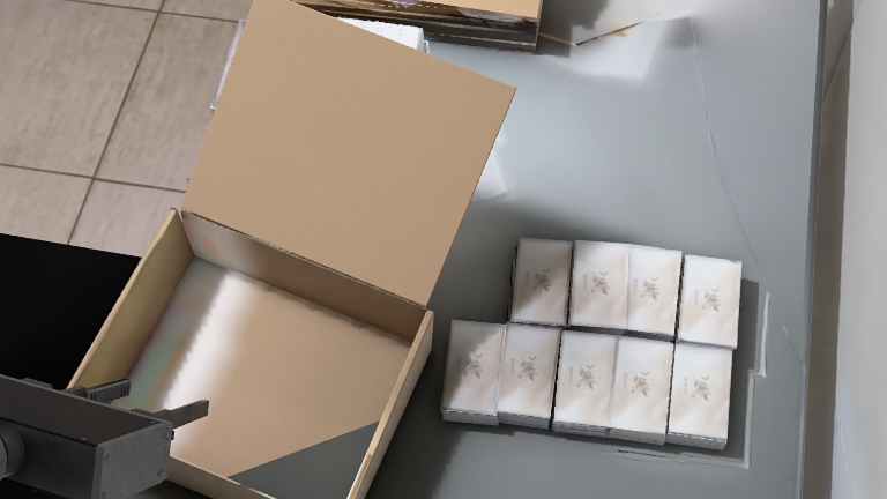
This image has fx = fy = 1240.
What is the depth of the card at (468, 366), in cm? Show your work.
Physical span ≈ 5.0 cm
Edge pixels: (446, 364), (501, 370)
Span in the image = sqrt((501 - 446)^2 + (370 - 364)^2) = 55 px
Distance = focal length * physical span / span in the image = 1240 * 5.0 / 55 = 112.7 cm
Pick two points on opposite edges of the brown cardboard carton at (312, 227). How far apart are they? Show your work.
Physical span ≈ 42.3 cm
Edge pixels: (194, 490), (397, 41)
Span in the image = sqrt((397 - 194)^2 + (490 - 41)^2) = 493 px
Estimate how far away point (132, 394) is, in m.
1.146
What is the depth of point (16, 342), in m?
1.847
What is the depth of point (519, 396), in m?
1.112
